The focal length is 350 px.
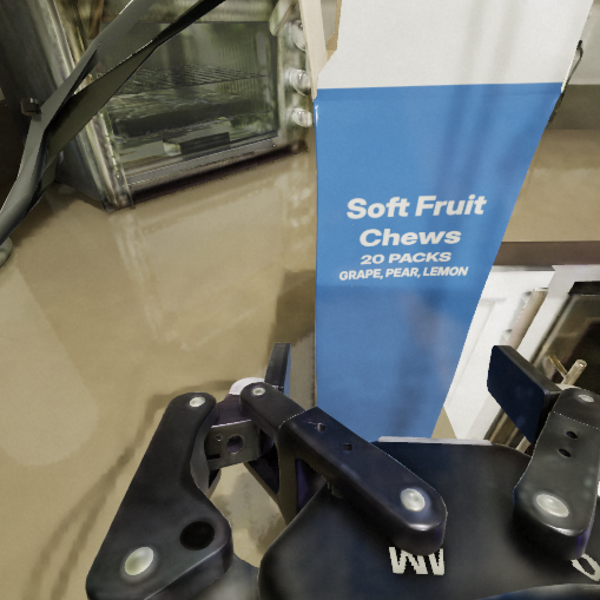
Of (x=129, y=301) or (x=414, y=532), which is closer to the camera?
(x=414, y=532)

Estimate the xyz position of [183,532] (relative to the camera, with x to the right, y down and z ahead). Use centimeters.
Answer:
(-2.2, 4.3, 6.7)

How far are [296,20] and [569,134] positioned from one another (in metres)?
0.789

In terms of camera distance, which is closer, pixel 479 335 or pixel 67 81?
pixel 67 81

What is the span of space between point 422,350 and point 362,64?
0.095m

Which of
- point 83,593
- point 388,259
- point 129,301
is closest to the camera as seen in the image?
point 388,259

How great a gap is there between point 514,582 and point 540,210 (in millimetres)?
618

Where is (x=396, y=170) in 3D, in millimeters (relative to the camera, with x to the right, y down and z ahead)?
(25, -33, 89)

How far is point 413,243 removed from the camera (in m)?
0.103

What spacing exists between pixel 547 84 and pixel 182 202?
548 mm

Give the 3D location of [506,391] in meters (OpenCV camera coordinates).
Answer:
(0.081, 0.036, 0.139)

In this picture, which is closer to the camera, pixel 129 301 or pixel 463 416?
pixel 129 301

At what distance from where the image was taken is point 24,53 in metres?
0.445

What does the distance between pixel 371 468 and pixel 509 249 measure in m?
0.490

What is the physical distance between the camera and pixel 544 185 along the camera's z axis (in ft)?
2.054

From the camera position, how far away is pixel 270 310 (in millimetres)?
352

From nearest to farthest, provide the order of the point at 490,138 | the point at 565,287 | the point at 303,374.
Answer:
the point at 490,138 < the point at 303,374 < the point at 565,287

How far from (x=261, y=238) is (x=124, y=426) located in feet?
0.926

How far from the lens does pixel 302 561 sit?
0.065 meters

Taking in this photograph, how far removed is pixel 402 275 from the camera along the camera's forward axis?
0.362ft

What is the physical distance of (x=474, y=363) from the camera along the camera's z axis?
2.053 ft

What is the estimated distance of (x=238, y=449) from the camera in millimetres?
111

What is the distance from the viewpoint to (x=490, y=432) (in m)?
0.807
